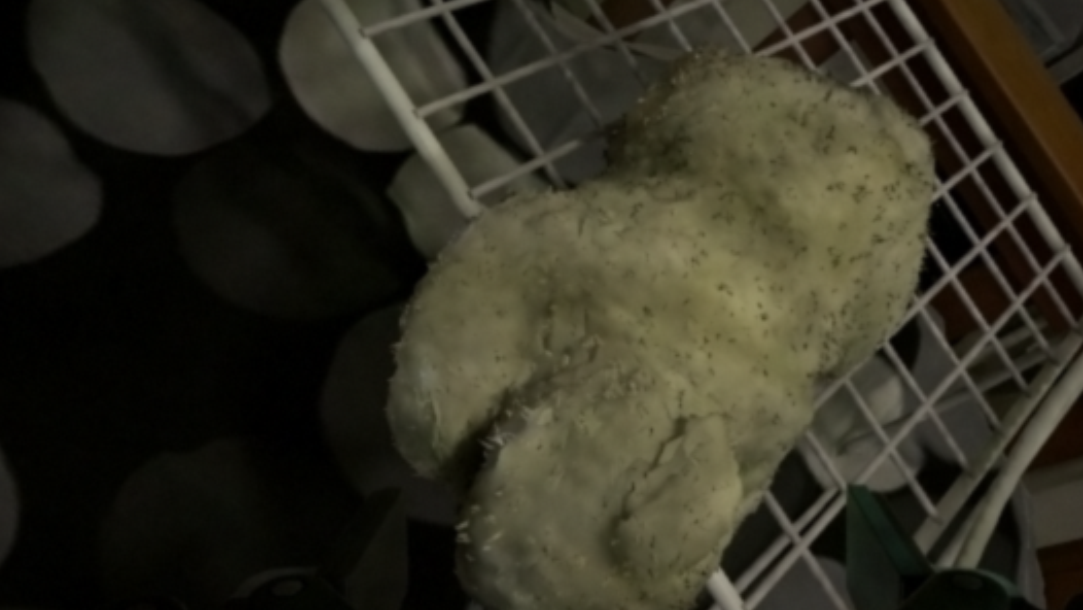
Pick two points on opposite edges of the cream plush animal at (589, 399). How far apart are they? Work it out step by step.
Real size ≈ 14.9 cm
Edges: (461, 583), (819, 72)
Apparent size = √((819 - 461)² + (583 - 72)²) = 624 px
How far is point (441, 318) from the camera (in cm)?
21.5
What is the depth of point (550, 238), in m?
0.219
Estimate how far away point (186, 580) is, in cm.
32.2
